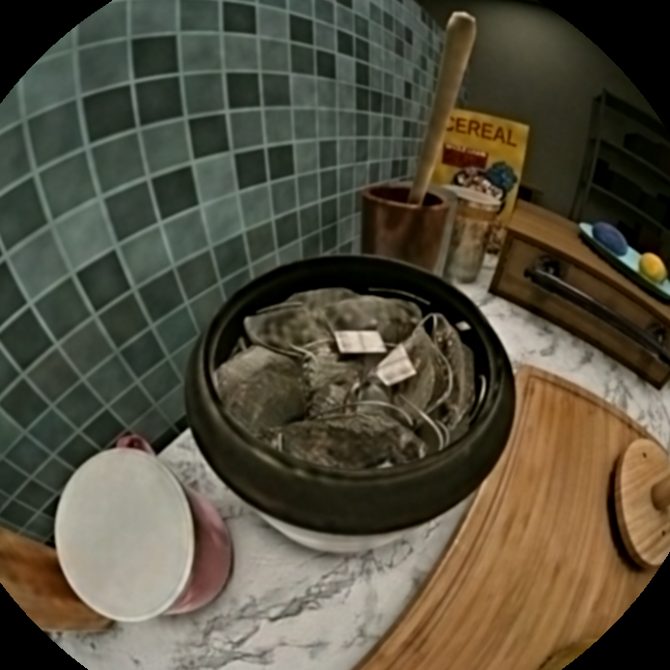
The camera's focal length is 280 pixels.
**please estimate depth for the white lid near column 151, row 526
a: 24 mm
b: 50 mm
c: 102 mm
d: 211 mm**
c: 102 mm

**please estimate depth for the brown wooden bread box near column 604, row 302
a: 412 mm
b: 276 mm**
b: 276 mm

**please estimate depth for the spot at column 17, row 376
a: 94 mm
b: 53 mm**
a: 94 mm

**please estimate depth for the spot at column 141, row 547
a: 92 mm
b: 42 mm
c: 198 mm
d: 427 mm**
a: 92 mm

